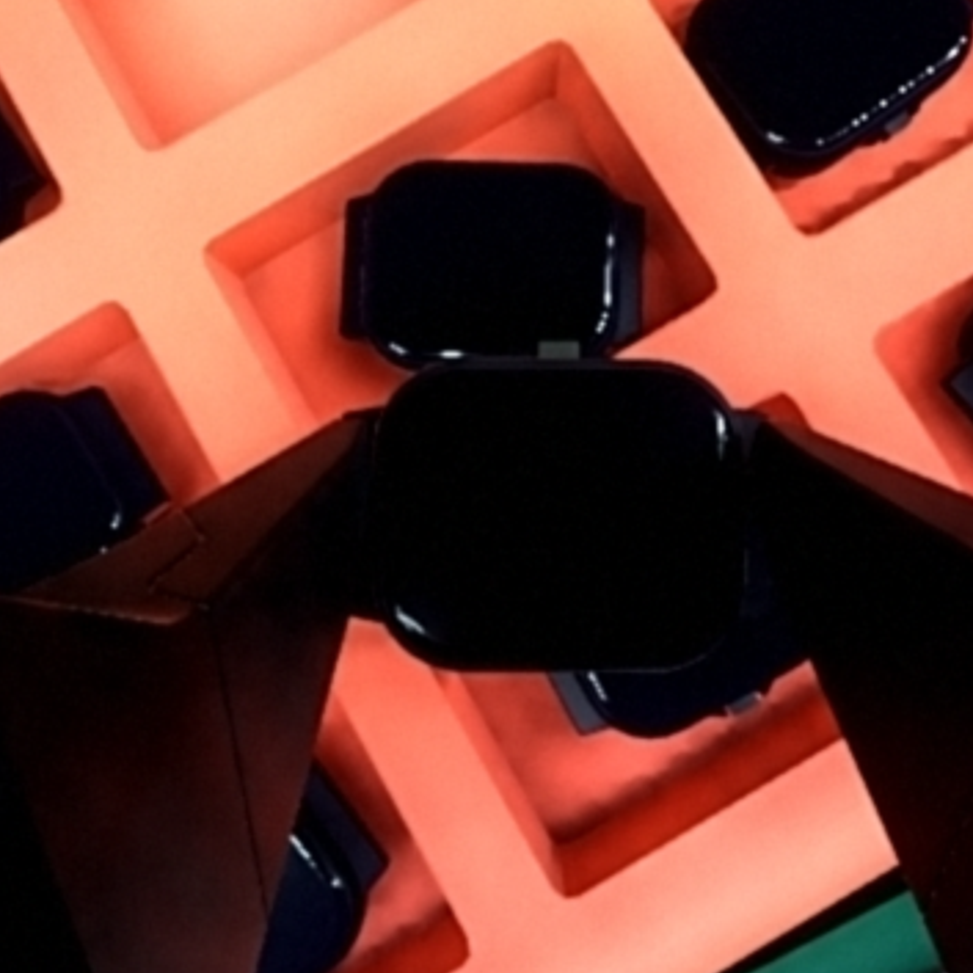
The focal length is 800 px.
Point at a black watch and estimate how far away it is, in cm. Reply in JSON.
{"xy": [740, 593], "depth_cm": 10.9}
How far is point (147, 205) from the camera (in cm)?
15.4
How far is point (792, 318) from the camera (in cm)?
14.7
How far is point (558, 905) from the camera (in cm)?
14.1
